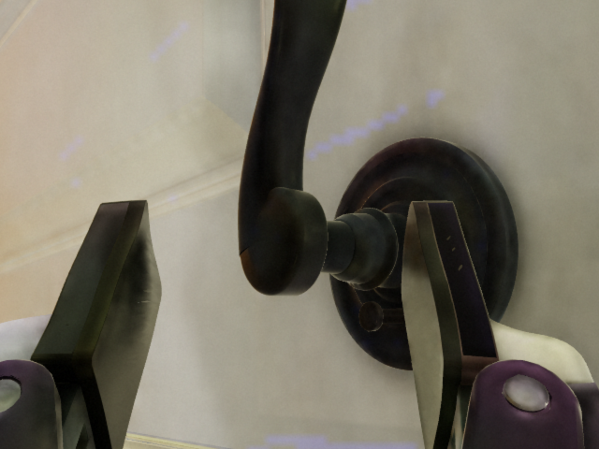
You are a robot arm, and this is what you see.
> Tell me which of point (370,219) and point (426,424) is more distant from the lens.
point (370,219)
> Depth to point (358,206), please. In inches, please. Digits only.
8.0
> Which is farther away in this picture, point (251,181) or point (89,115)?
point (89,115)
> Is the separation between point (401,98) and the camera under 5 inches? Return a boolean.
False
> Guess how far point (562,25) is from the lens. In inches, please. Digits only.
6.4
> In the actual world, point (370,219) is how far from point (562,25) in inches? Digits only.
2.6
